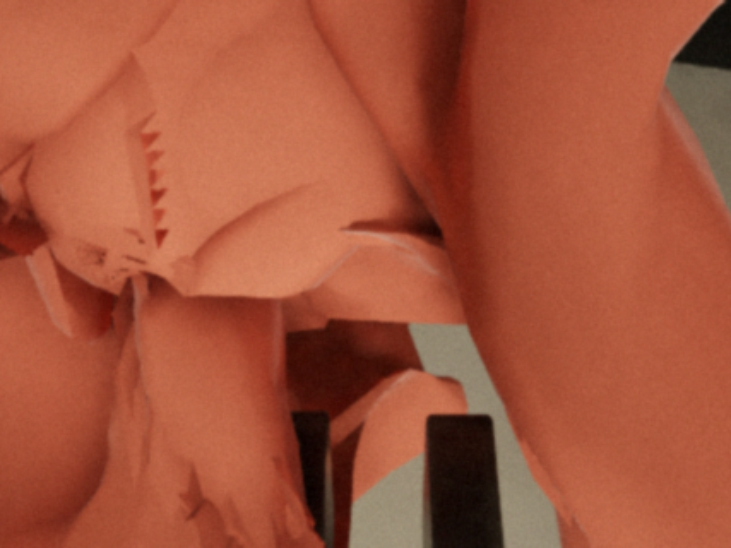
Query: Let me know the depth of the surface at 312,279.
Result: 93 millimetres
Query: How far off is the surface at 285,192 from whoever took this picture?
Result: 91 millimetres
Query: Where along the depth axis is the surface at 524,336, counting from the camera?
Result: 72 millimetres
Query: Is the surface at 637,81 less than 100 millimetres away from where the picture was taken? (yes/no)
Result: yes
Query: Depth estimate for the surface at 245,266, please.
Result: 92 millimetres
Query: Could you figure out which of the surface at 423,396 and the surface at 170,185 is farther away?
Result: the surface at 423,396
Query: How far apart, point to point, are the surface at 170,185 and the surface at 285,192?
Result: 11 millimetres
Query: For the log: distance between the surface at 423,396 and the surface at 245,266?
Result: 98 millimetres
